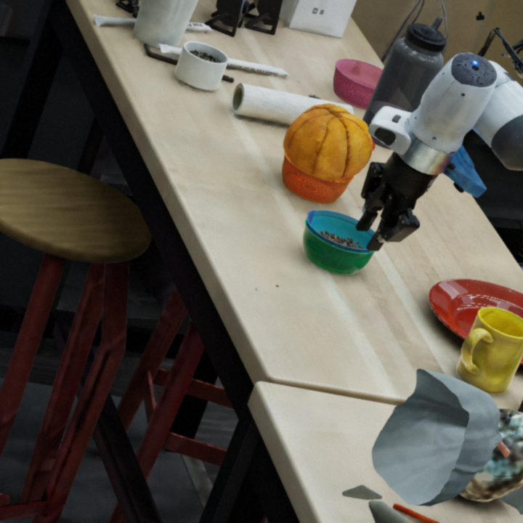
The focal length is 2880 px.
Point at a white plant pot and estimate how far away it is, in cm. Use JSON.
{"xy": [207, 63], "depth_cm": 483.5}
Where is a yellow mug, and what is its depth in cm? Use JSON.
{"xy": [487, 365], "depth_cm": 419.6}
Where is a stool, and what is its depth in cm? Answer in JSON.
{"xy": [65, 225], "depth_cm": 495.4}
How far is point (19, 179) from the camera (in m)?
5.05
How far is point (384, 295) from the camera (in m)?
4.39
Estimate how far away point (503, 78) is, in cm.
424.0
